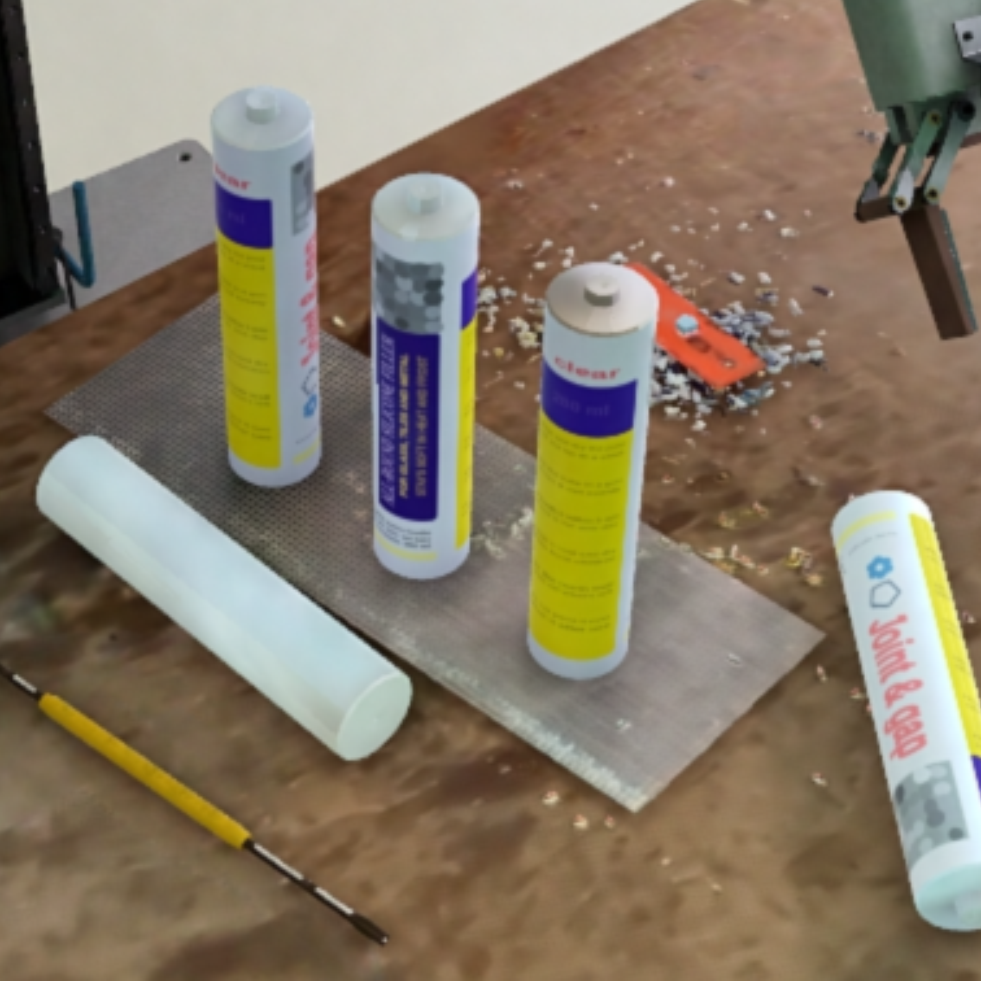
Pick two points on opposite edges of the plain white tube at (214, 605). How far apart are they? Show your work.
True span ≈ 4.6 cm
Edge pixels: (192, 633), (254, 556)
Apparent span = √((254 − 192)² + (633 − 556)²) = 99 px
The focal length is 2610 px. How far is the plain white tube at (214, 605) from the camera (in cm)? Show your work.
Distance = focal length × true span ÷ apparent span = 2610 × 4.6 ÷ 99 = 121.3 cm
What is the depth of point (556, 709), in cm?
120.7
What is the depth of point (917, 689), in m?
1.15
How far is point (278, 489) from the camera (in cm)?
131.7
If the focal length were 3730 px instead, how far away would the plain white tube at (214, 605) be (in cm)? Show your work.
Distance = focal length × true span ÷ apparent span = 3730 × 4.6 ÷ 99 = 173.3 cm
